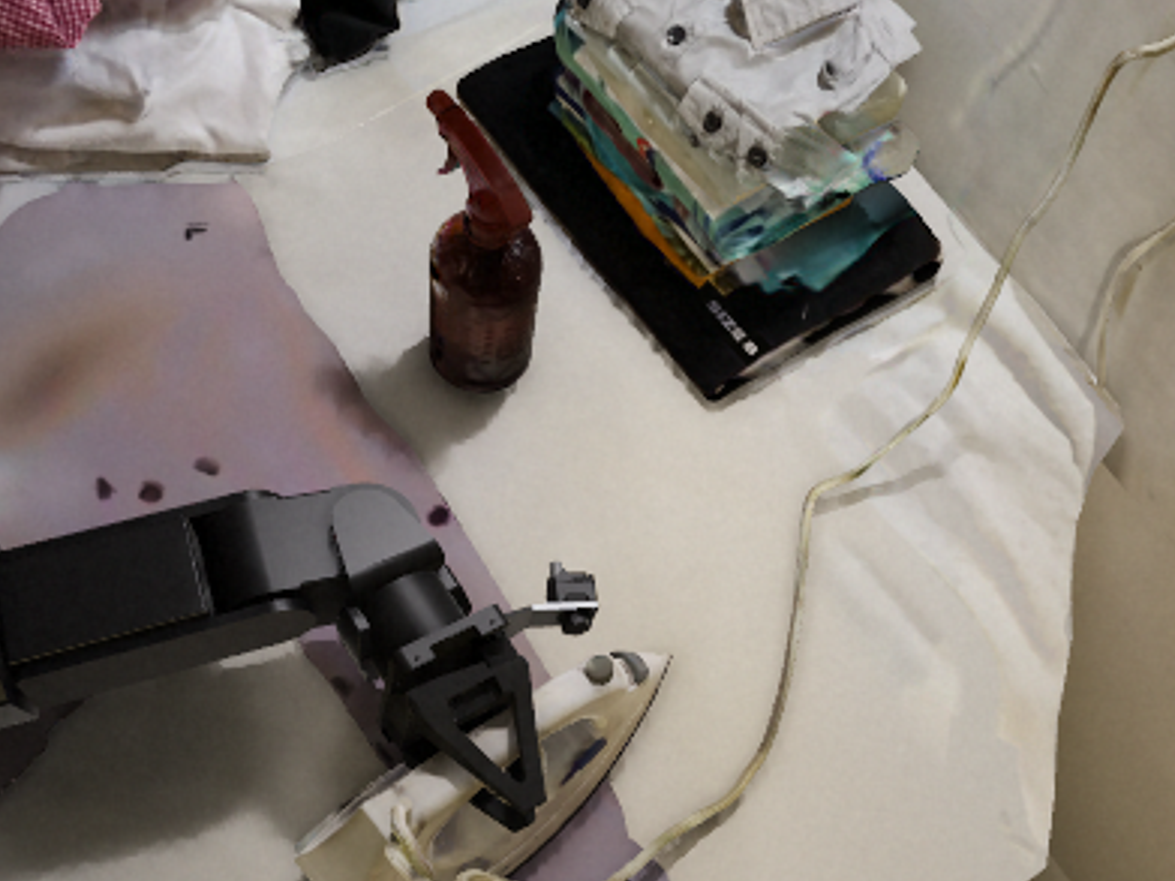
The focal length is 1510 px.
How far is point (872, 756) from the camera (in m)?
0.99
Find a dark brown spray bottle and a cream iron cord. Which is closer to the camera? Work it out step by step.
Dark brown spray bottle: at (476, 281), depth ≈ 93.1 cm
Cream iron cord: at (404, 861), depth ≈ 75.4 cm
Compare the depths: 75.4 < 93.1
Closer: cream iron cord
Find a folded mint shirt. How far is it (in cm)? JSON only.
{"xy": [875, 151], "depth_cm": 103.3}
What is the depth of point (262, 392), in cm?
100.3
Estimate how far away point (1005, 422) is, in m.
1.13
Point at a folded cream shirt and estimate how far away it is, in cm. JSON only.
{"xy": [626, 88], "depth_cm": 101.1}
